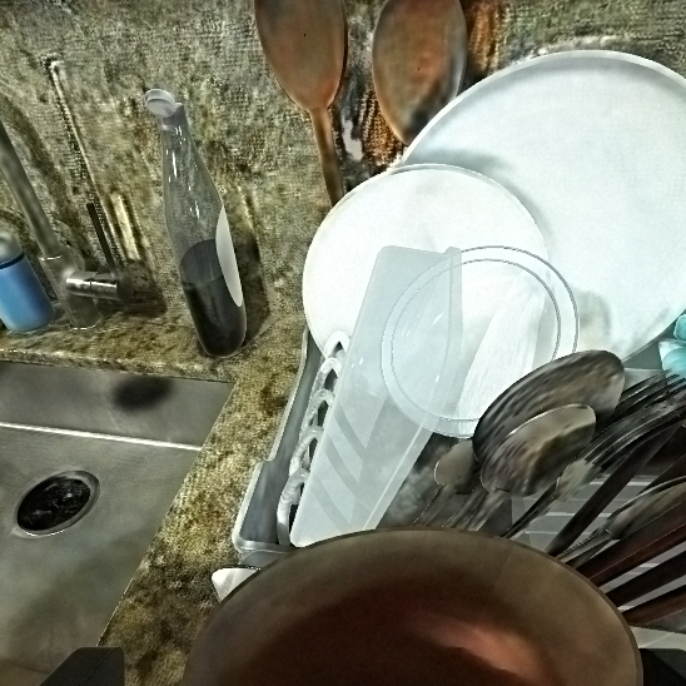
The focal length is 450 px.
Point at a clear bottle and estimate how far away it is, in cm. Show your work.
Pixel: (183, 160)
Edges: (163, 90), (229, 355)
Apparent size = √((229 − 163)² + (355 − 90)²) = 273 px
Actual size ≈ 26.7 cm
Distance from the camera = focal length × actual size / apparent size = 450 × 26.7 / 273 = 44.0 cm
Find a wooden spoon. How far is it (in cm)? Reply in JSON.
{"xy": [284, 26], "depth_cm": 35.6}
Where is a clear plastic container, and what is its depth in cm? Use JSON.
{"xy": [376, 403], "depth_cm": 19.5}
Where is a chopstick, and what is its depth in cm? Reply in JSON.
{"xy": [601, 496], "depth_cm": 20.0}
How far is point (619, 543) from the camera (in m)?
0.179
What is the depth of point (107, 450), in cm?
66.9
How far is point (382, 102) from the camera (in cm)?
36.2
